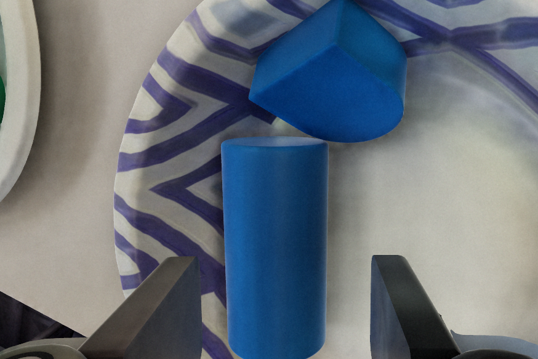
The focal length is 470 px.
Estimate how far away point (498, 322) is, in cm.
12.5
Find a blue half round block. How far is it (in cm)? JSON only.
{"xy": [319, 71], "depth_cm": 10.0}
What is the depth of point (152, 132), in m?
0.124
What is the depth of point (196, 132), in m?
0.131
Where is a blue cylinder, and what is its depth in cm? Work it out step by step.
Pixel: (295, 247)
Endpoints: (224, 250), (327, 250)
Size in pixels = 327 − 224 = 103 px
Actual size ≈ 2.8 cm
Depth = focal length × actual size ÷ size in pixels = 470 × 2.8 ÷ 103 = 12.8 cm
